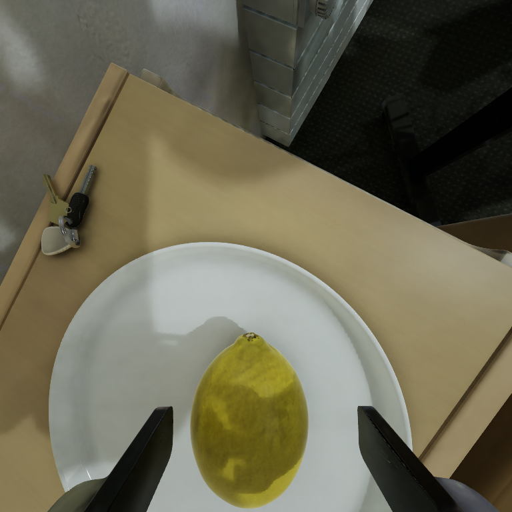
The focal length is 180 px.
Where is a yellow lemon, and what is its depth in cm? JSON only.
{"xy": [242, 445], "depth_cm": 7.2}
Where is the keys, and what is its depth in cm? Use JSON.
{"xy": [61, 237], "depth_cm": 15.7}
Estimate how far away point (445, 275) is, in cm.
12.4
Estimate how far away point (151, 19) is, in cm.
23.8
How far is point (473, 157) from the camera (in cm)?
74.4
